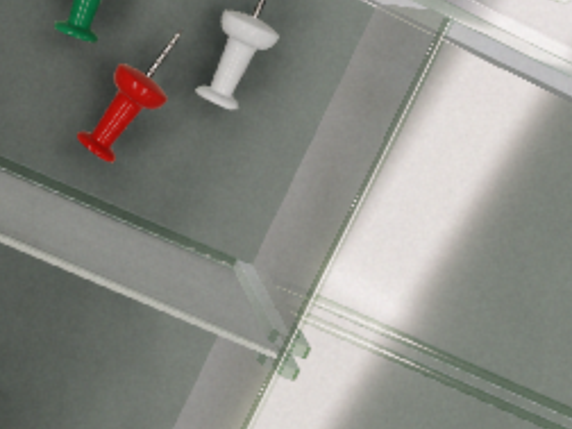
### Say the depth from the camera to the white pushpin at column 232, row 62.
Roughly 19.0cm

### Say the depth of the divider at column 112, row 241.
Roughly 18.2cm

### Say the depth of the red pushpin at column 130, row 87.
Roughly 18.6cm

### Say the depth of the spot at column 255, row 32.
Roughly 18.7cm

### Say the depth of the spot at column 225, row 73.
Roughly 19.0cm

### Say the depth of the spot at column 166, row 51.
Roughly 18.9cm

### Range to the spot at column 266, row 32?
Roughly 18.7cm

